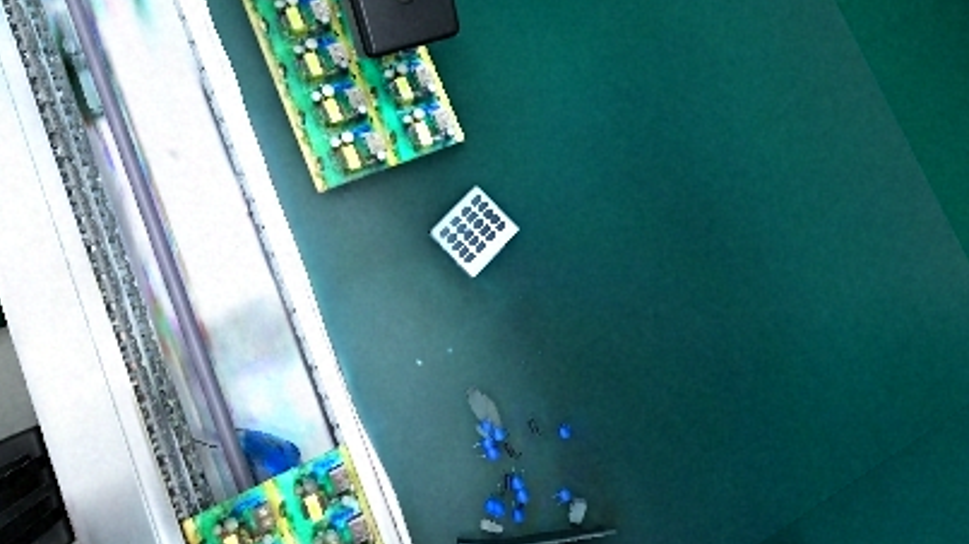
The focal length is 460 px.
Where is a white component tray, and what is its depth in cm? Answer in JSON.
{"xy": [458, 229], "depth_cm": 29.1}
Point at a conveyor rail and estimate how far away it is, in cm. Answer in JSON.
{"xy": [63, 369], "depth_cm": 25.9}
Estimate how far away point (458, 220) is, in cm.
29.2
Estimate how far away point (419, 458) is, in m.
0.273
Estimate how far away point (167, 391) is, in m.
0.296
